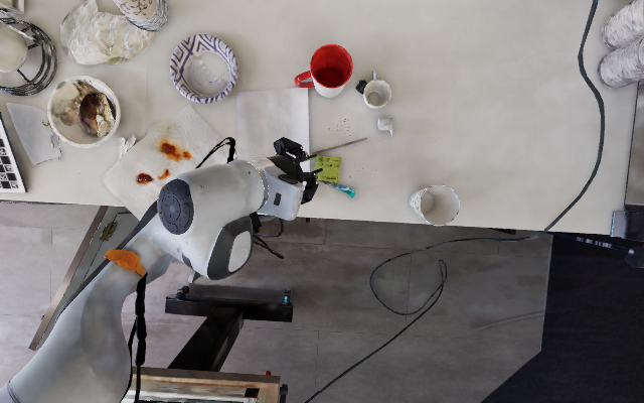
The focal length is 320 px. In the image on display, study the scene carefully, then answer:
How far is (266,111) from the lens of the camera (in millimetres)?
768

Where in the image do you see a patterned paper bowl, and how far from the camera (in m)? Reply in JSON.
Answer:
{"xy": [200, 62], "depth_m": 0.757}

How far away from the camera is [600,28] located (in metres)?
0.781

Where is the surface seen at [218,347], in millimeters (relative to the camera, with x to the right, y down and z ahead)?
(-375, 528, 1162)

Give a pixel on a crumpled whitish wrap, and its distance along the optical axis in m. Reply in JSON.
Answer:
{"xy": [87, 44], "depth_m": 0.703}

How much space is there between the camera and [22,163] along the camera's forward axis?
76.1 centimetres

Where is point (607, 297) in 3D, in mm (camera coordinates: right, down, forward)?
(1547, 521, 1735)

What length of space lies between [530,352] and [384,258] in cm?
96.0

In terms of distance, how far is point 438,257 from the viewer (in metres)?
1.692

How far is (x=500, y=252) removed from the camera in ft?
5.578

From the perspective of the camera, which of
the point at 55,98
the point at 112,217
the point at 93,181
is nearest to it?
the point at 55,98

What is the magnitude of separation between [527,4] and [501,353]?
168.5 centimetres

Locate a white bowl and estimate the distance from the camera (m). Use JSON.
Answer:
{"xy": [62, 110], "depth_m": 0.722}

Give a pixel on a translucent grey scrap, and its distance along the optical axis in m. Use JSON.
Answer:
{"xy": [46, 139], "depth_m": 0.758}

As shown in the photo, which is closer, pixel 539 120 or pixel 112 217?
pixel 539 120

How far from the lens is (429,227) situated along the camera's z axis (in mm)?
1680

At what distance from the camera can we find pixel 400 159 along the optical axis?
2.582 ft

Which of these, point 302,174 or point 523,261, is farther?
point 523,261

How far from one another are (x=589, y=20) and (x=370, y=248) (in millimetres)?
1238

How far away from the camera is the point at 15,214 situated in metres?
1.612

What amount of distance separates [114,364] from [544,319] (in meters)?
2.035
